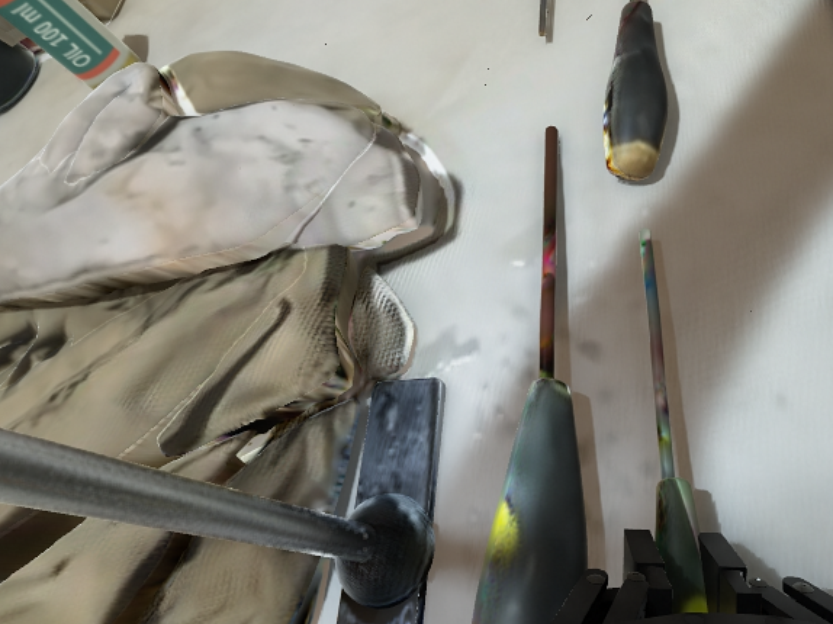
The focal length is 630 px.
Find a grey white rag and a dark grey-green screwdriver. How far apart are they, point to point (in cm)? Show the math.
Grey white rag: at (99, 230), depth ≈ 25.4 cm
Dark grey-green screwdriver: at (511, 598), depth ≈ 17.7 cm
Offset in the image plane ≈ 19.9 cm
Depth offset = 25.4 − 17.7 = 7.7 cm
Straight-line distance = √(offset in the image plane² + depth offset²) = √(19.9² + 7.7²) = 21.3 cm
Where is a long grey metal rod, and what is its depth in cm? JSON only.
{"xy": [70, 482], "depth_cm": 11.7}
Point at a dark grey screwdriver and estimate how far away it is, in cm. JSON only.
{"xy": [637, 71], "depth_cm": 26.2}
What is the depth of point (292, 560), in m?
0.218
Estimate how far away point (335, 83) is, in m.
0.314
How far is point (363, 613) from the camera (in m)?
0.215
